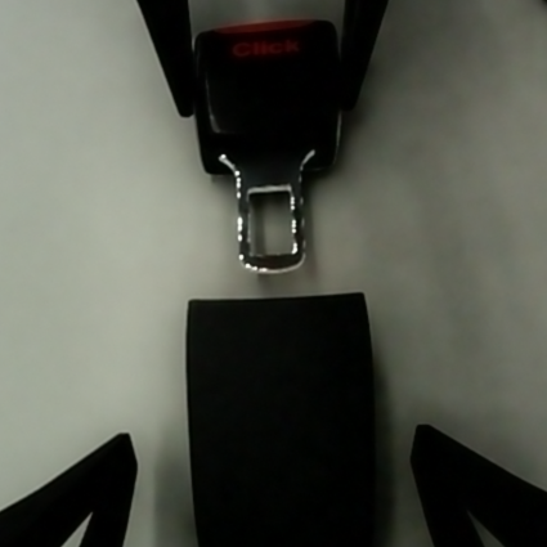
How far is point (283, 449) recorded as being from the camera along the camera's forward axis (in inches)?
3.71

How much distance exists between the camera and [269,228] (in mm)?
152

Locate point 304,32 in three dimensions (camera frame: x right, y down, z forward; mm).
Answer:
(9, -73, 143)

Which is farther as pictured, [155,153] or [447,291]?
[155,153]

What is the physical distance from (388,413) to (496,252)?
0.069 meters

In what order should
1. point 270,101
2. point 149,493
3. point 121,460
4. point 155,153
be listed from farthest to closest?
point 155,153 → point 270,101 → point 149,493 → point 121,460

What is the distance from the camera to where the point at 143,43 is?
0.185m

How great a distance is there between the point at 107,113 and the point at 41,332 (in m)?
0.093

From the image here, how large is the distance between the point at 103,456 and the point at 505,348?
128 millimetres

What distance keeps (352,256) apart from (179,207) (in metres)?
0.067

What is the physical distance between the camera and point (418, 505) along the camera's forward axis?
11.6 cm

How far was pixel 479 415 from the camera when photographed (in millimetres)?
127

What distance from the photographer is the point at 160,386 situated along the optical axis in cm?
13.0

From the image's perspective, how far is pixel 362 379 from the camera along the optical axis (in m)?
0.100

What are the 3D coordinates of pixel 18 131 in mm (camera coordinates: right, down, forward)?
(-105, -55, 169)

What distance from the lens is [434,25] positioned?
186 millimetres

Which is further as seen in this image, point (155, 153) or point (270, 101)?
point (155, 153)

